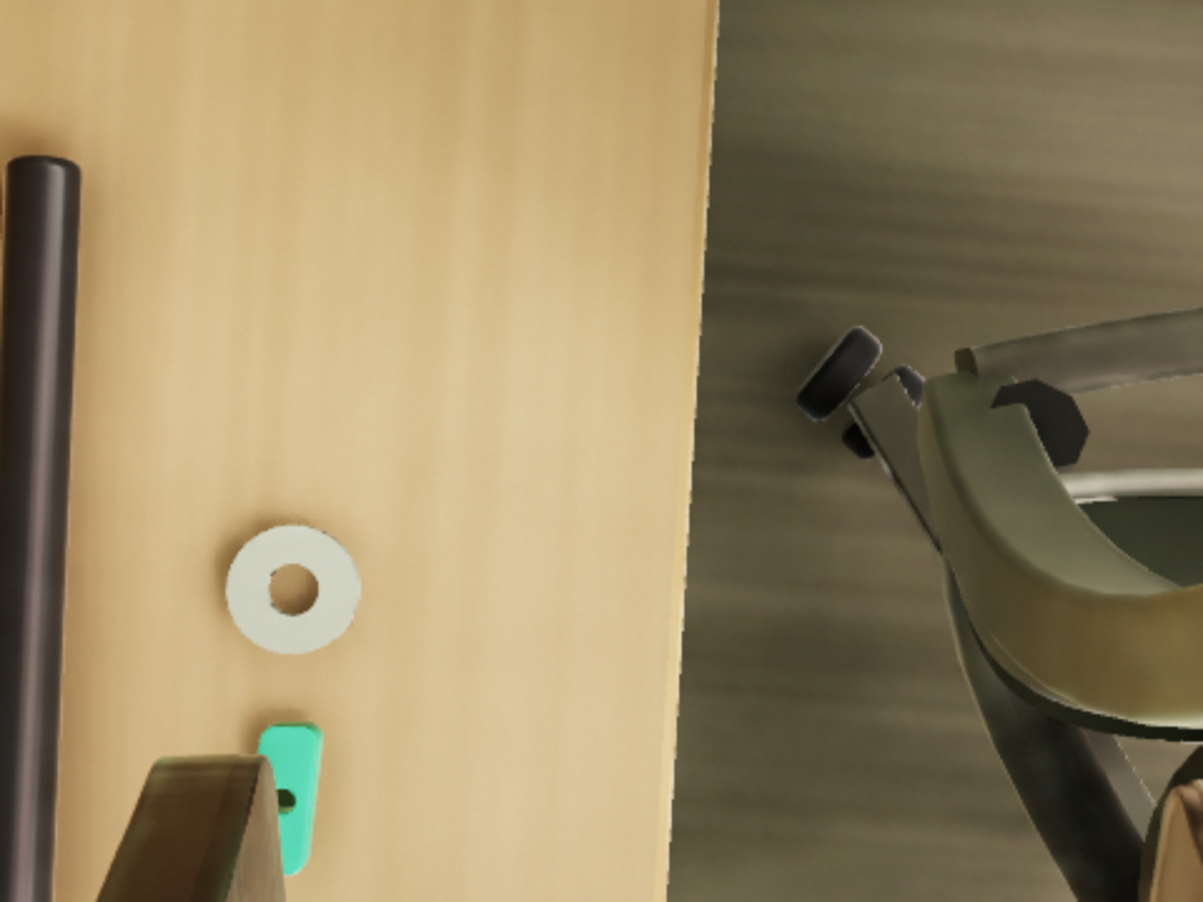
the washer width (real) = 0.8 inches
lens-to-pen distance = 10.3 inches
